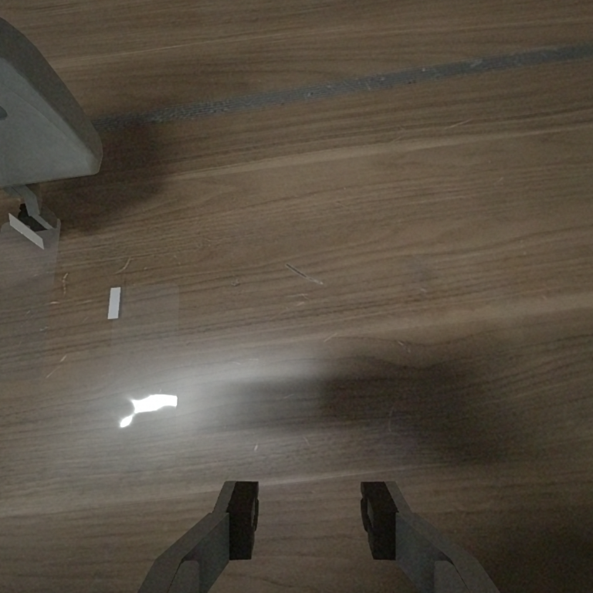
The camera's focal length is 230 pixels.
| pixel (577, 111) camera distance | 23.7 cm |
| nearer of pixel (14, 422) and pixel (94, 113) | pixel (14, 422) |
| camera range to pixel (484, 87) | 24.6 cm |
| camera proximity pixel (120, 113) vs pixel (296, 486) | pixel (296, 486) |
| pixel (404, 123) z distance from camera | 24.1 cm |
